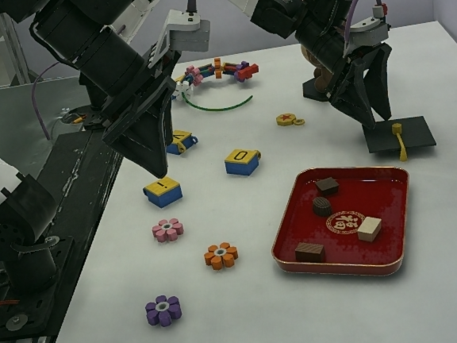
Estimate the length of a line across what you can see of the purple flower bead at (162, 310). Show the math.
Physical span ≈ 4.2 cm
Edges: (146, 315), (180, 306)
Span in pixels = √((180 − 146)² + (315 − 306)²) = 35 px
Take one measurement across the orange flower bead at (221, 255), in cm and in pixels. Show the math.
Physical span ≈ 4.4 cm
Edges: (205, 260), (237, 252)
Span in pixels = √((237 − 205)² + (260 − 252)²) = 33 px
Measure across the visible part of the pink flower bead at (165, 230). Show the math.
Physical span ≈ 4.6 cm
Edges: (152, 232), (183, 228)
Span in pixels = √((183 − 152)² + (232 − 228)²) = 31 px
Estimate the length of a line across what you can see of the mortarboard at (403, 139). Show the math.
Physical span ≈ 10.4 cm
Edges: (367, 144), (433, 136)
Span in pixels = √((433 − 367)² + (144 − 136)²) = 66 px
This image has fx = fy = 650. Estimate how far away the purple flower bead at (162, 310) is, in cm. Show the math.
Distance from the camera = focal length × physical span ÷ span in pixels = 650 × 4.2 ÷ 35 = 78.0 cm
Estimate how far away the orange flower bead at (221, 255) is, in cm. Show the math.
Distance from the camera = focal length × physical span ÷ span in pixels = 650 × 4.4 ÷ 33 = 86.7 cm
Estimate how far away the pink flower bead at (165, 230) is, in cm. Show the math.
Distance from the camera = focal length × physical span ÷ span in pixels = 650 × 4.6 ÷ 31 = 96.5 cm
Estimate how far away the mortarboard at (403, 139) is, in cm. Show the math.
Distance from the camera = focal length × physical span ÷ span in pixels = 650 × 10.4 ÷ 66 = 102.4 cm
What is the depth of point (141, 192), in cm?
109.0
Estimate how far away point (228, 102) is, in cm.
136.6
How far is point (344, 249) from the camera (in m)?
0.854
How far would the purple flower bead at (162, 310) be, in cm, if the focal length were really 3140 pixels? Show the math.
Distance from the camera = focal length × physical span ÷ span in pixels = 3140 × 4.2 ÷ 35 = 376.8 cm
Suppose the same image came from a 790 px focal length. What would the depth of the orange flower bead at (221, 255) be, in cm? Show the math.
Distance from the camera = focal length × physical span ÷ span in pixels = 790 × 4.4 ÷ 33 = 105.3 cm
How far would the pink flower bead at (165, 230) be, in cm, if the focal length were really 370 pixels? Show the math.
Distance from the camera = focal length × physical span ÷ span in pixels = 370 × 4.6 ÷ 31 = 54.9 cm
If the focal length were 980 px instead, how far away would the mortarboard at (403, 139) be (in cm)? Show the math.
Distance from the camera = focal length × physical span ÷ span in pixels = 980 × 10.4 ÷ 66 = 154.4 cm
